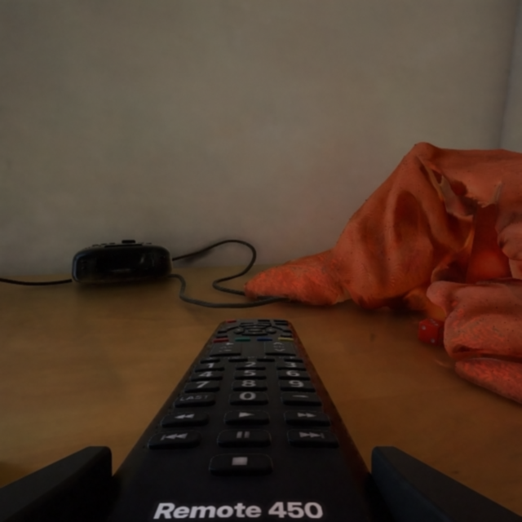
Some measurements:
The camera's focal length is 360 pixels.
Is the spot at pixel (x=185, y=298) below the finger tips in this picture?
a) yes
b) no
b
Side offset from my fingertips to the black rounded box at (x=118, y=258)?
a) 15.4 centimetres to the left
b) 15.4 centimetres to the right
a
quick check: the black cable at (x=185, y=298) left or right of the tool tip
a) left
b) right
a
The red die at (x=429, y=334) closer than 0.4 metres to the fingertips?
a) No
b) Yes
b
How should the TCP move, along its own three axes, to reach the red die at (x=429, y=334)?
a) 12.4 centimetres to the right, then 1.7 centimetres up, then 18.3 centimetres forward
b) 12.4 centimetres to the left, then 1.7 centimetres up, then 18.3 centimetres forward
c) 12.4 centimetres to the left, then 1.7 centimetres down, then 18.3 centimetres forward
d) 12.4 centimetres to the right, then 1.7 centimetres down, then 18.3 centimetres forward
d
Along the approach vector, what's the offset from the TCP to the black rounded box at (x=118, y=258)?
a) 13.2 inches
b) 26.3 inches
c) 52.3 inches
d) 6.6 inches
a
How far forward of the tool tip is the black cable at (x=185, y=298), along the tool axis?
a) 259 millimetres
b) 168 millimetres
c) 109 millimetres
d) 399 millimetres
a
